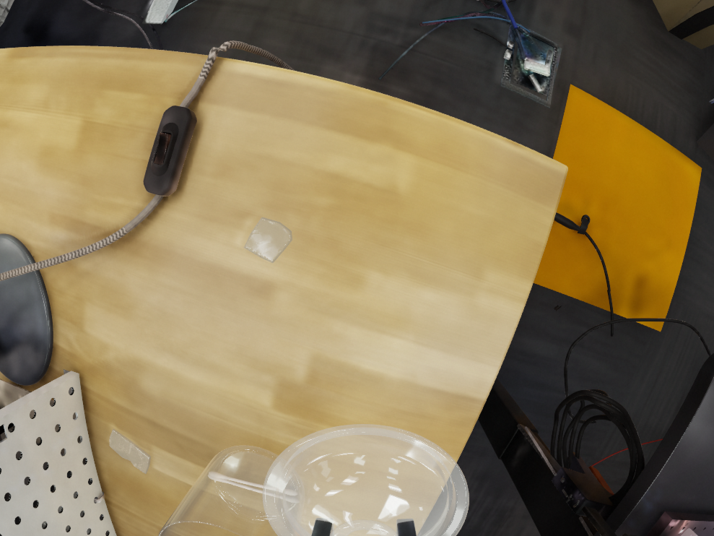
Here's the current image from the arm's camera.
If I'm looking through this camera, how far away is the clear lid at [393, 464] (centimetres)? Its depth is about 13.4 centimetres.
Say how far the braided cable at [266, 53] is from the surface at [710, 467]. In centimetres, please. About 56.0 centimetres, straight-line.
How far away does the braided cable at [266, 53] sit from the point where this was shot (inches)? The braided cable at [266, 53] sits about 11.1 inches away.
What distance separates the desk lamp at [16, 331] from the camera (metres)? 0.260 metres, roughly.
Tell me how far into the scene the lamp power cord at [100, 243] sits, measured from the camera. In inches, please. I'd estimate 9.3 inches.
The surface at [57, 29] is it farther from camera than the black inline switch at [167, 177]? yes
